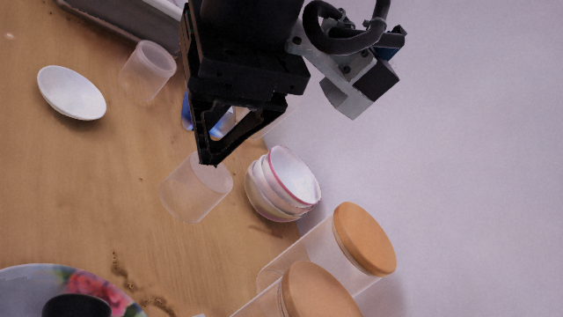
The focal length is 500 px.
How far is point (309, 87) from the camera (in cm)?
91.5
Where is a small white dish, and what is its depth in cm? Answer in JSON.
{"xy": [91, 105], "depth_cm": 63.4}
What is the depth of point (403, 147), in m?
0.73
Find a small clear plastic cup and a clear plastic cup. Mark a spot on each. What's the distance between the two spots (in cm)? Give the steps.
Small clear plastic cup: pixel (197, 185), depth ≈ 60.3 cm
Clear plastic cup: pixel (140, 75), depth ≈ 70.8 cm
Difference in the image plane ≈ 17.9 cm
Depth difference = 70.8 - 60.3 = 10.5 cm
Distance = sqrt(difference in the image plane^2 + depth difference^2) = sqrt(17.9^2 + 10.5^2) = 20.8 cm
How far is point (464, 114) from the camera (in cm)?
68.2
